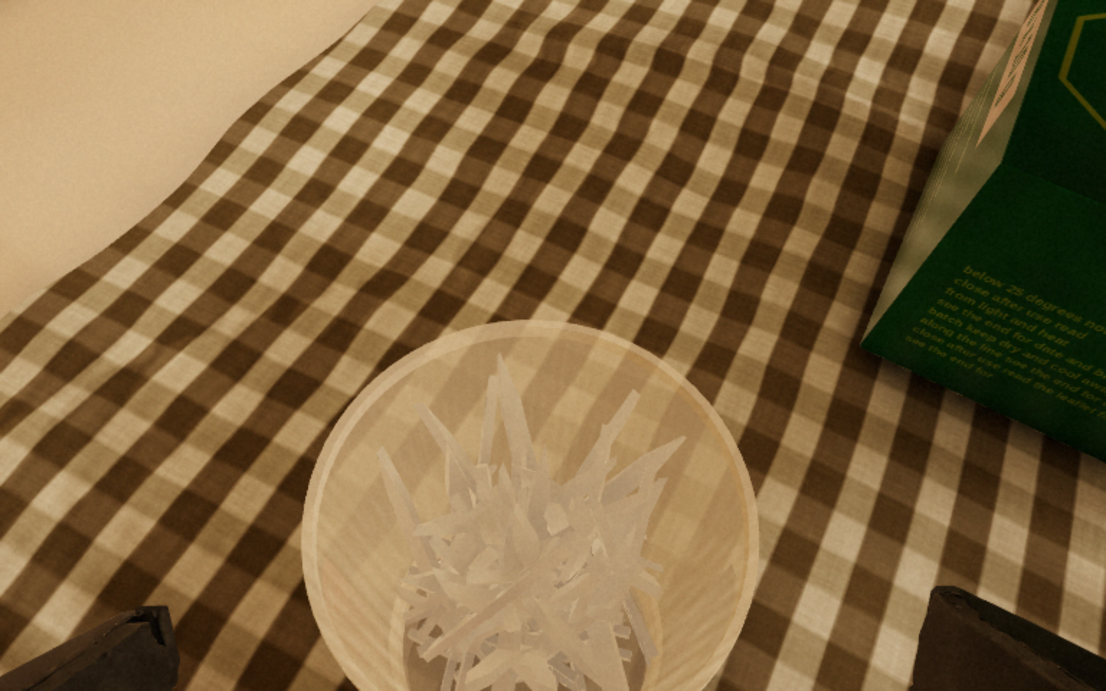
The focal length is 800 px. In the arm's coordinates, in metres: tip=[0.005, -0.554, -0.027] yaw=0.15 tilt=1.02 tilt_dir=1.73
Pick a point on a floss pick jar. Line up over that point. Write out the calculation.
Floss pick jar: pixel (415, 563)
Where the gripper would land: (543, 657)
Offset right in the image ≈ -0.017 m
Offset up in the image ≈ 0.013 m
Image right, in the arm's axes = (cos(yaw), sin(yaw)) = (cos(0.15), sin(0.15)) = (0.989, 0.149)
Image up, in the arm's axes = (-sin(yaw), cos(yaw)) = (-0.149, 0.989)
Move = offset right × image right + offset up × image up = -0.017 × (0.989, 0.149) + 0.013 × (-0.149, 0.989) = (-0.019, 0.010) m
Target = tip + move = (0.005, -0.554) + (-0.019, 0.010) = (-0.014, -0.544) m
Length of the move = √((-0.019)² + 0.010²) = 0.021 m
Lined up before the move (within 0.02 m)? 0.021 ≥ 0.02, so no
